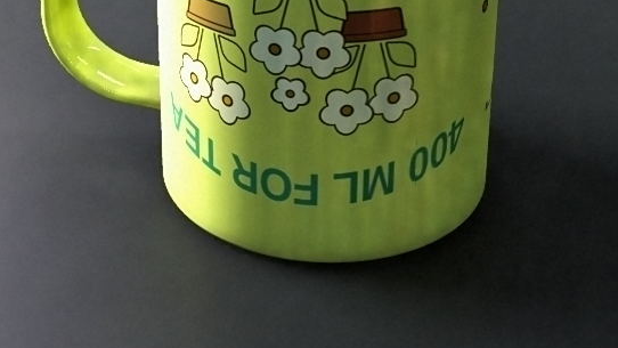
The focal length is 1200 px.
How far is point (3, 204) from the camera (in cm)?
31.6
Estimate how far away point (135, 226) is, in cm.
30.5
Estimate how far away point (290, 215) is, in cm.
28.2
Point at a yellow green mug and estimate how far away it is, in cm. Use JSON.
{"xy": [278, 2], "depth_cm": 26.0}
